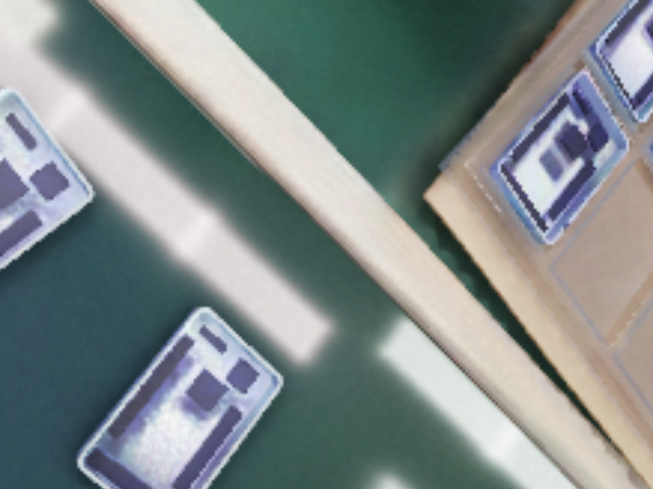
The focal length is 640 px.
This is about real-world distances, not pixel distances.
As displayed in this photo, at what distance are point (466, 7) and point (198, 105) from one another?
0.648 feet

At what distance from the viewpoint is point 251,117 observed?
34.8 cm

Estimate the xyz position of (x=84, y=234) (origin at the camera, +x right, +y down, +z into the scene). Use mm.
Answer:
(-123, -5, 303)

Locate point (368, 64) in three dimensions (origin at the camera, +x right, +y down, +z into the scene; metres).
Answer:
(0.018, -0.107, 0.393)

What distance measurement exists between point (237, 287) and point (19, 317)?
11.4 centimetres

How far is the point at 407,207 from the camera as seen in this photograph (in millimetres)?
404

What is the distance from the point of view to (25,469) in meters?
0.285

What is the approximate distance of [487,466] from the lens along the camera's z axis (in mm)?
432

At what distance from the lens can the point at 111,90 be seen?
1.025 feet

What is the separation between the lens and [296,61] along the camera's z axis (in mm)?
368

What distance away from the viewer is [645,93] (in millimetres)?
483

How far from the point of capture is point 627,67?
18.78 inches

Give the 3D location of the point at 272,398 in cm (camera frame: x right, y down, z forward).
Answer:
(-3.3, 8.2, 34.3)

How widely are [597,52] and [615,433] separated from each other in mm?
253

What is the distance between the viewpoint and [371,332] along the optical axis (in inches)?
15.33
